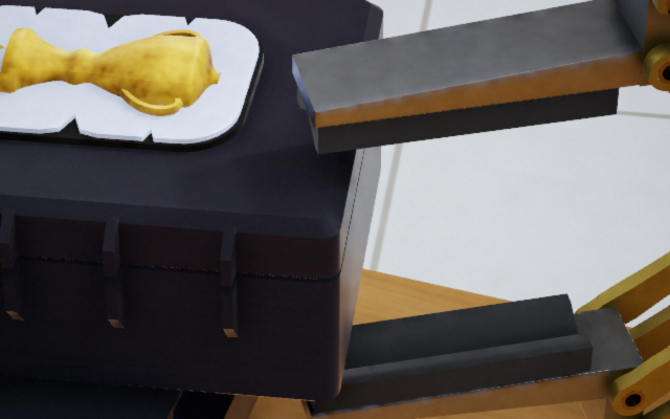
* **the spot at (274, 368) depth value:** 0.57 m
* **spatial distance the spot at (274, 368) to the spot at (192, 356):** 0.02 m
* **depth of the spot at (27, 13):** 0.60 m
